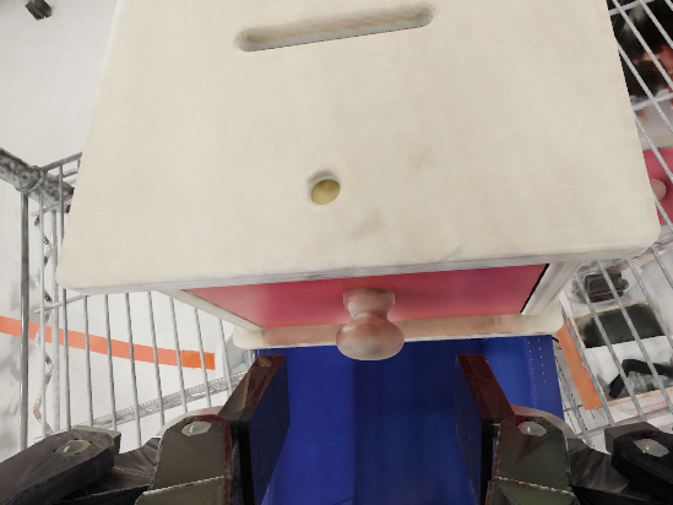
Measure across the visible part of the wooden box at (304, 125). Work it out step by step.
True size ≈ 14.9 cm
Edge pixels: (78, 171), (620, 62)
Size in pixels = √((620 − 78)² + (171 − 62)²) = 553 px
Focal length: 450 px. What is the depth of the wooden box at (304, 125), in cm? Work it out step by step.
Depth = focal length × true size / size in pixels = 450 × 14.9 / 553 = 12.1 cm
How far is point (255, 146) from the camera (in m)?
0.122
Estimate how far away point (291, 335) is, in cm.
20.9
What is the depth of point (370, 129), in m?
0.118
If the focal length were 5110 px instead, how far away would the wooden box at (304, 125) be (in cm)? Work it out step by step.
Depth = focal length × true size / size in pixels = 5110 × 14.9 / 553 = 137.7 cm
